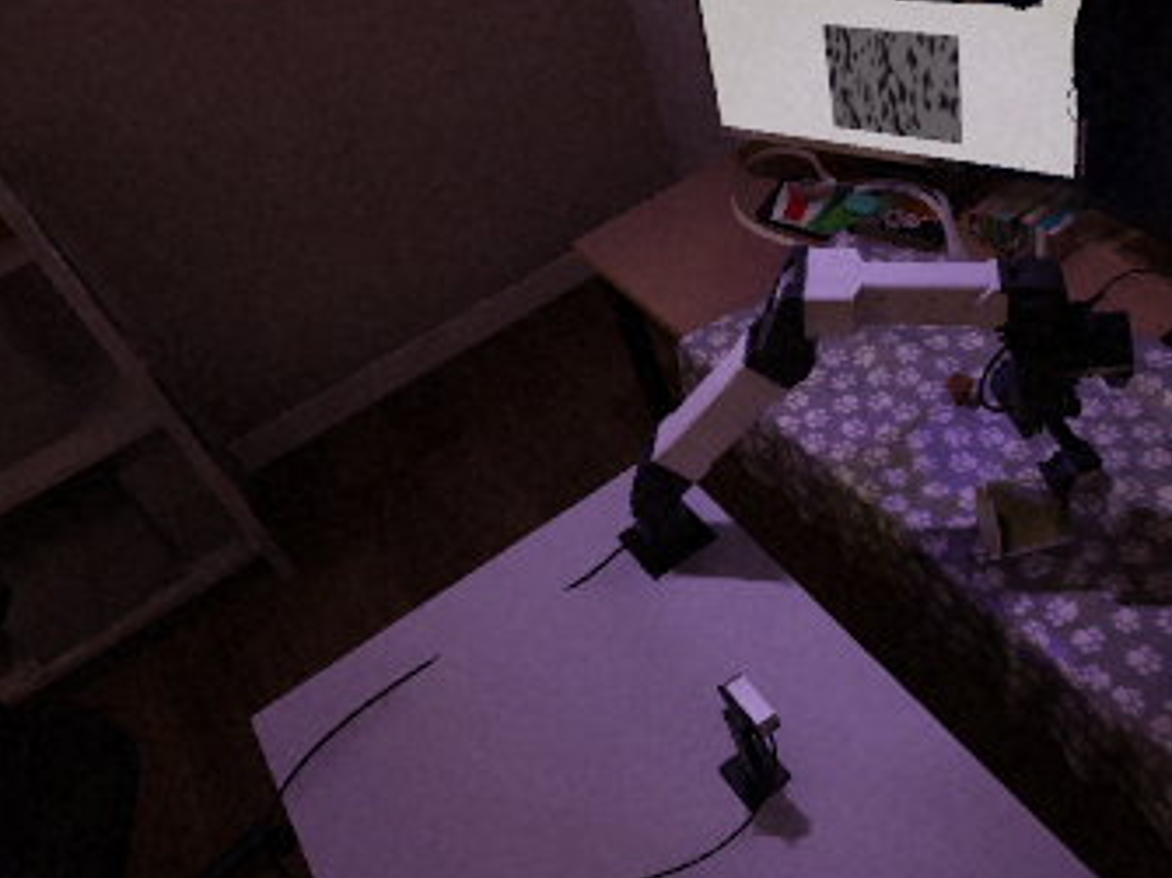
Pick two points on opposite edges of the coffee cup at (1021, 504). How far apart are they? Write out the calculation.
True size ≈ 7.9 cm
Endpoints: (1015, 479), (1033, 549)
Apparent size = √((1033 - 1015)² + (549 - 479)²) = 72 px
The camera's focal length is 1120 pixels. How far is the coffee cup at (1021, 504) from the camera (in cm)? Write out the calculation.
Distance = focal length · true size / apparent size = 1120 · 7.9 / 72 = 122.9 cm
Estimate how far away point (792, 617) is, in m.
1.286
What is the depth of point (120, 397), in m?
2.292
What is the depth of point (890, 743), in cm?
114.8
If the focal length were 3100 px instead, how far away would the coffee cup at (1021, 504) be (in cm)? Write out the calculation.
Distance = focal length · true size / apparent size = 3100 · 7.9 / 72 = 340.1 cm
